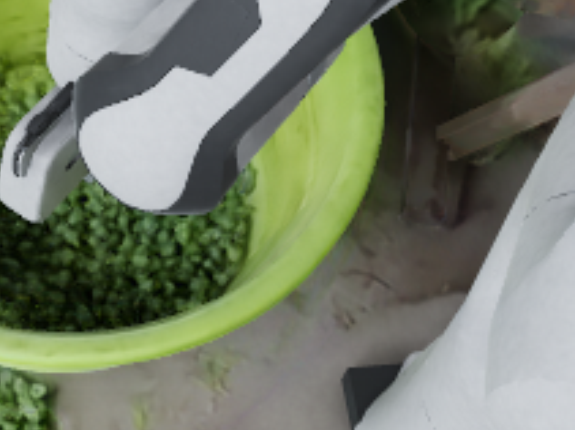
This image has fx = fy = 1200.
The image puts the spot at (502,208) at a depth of 109.1 centimeters.
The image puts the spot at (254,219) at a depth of 101.4 centimeters.
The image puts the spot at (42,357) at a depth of 73.9 centimeters.
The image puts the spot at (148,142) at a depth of 60.3 centimeters.
